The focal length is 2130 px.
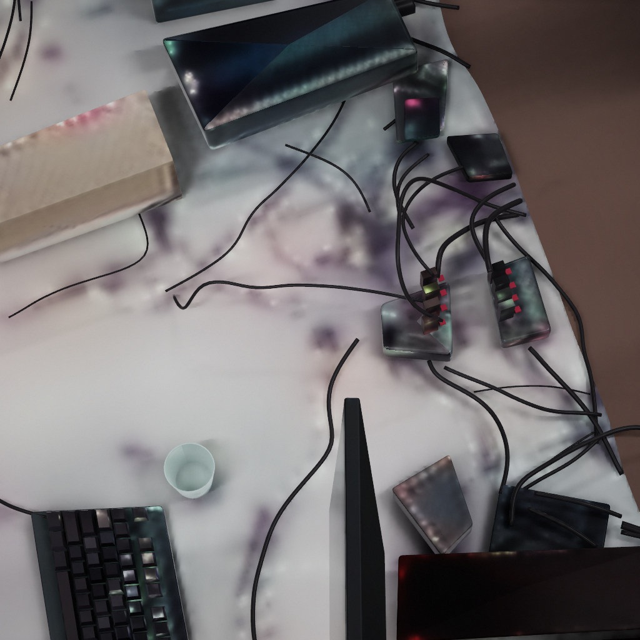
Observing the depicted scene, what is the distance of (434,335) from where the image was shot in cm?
222.3

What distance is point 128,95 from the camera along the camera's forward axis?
88.29 inches

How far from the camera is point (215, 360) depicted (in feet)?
7.383

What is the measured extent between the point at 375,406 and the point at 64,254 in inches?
14.84

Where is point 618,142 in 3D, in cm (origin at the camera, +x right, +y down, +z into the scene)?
(32.5, -19.3, 231.8)

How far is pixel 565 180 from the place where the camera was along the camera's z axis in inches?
90.75

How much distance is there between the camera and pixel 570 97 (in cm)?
233.8

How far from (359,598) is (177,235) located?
0.701m

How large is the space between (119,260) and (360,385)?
0.971ft

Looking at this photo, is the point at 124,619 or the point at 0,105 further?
the point at 0,105

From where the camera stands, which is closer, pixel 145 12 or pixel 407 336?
pixel 407 336

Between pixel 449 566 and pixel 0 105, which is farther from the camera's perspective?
pixel 0 105

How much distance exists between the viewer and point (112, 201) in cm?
225.3

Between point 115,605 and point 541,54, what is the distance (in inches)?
30.19

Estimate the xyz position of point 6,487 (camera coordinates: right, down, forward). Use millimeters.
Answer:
(-326, 174, 2211)

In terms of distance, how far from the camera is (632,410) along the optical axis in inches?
87.26

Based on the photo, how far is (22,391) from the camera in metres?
2.245
